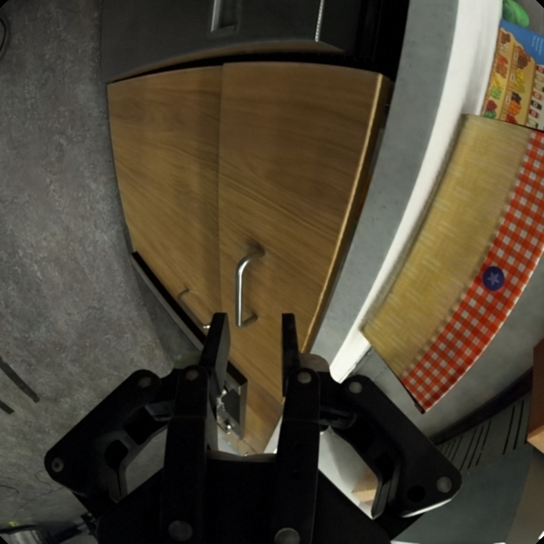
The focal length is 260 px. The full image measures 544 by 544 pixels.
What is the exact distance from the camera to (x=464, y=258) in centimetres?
15.9

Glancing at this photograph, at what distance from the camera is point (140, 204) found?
560 mm

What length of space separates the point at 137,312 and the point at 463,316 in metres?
1.26

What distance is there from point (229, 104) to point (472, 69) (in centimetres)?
21.8

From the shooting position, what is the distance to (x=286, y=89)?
6.12 inches

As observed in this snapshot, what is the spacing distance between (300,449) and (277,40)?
0.20 meters

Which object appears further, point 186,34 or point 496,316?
point 186,34

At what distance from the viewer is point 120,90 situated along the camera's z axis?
41.1 cm

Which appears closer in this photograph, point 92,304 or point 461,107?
point 461,107

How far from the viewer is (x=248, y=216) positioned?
0.823 feet

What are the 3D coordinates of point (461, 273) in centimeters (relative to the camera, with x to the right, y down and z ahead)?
(14.3, 0.1, 16.2)

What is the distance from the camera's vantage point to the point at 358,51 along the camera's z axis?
0.396 feet

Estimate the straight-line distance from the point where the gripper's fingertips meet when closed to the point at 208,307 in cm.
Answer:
36.9

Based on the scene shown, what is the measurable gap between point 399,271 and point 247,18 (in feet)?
0.75

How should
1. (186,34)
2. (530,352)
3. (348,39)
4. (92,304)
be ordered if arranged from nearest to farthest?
(348,39), (186,34), (530,352), (92,304)

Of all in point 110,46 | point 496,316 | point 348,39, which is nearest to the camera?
point 348,39

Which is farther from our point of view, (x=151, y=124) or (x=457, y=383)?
(x=457, y=383)

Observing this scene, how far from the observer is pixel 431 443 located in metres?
0.06

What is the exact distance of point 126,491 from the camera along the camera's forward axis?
6.1 centimetres

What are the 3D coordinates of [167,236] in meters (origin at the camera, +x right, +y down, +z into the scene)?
(-0.211, -0.071, 0.495)

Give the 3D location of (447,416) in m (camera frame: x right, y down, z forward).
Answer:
(0.788, 0.651, 0.863)

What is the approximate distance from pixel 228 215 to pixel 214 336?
18.6 cm

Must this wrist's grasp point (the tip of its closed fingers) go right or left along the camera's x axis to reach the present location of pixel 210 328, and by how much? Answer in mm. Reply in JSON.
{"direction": "left", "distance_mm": 20}

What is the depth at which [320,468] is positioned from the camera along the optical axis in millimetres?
1278

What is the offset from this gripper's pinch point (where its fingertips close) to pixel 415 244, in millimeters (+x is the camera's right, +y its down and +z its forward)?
(127, -51, 58)

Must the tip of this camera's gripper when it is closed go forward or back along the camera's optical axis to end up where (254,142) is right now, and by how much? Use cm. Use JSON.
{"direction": "forward", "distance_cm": 6.6}

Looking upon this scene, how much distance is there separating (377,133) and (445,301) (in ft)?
0.44
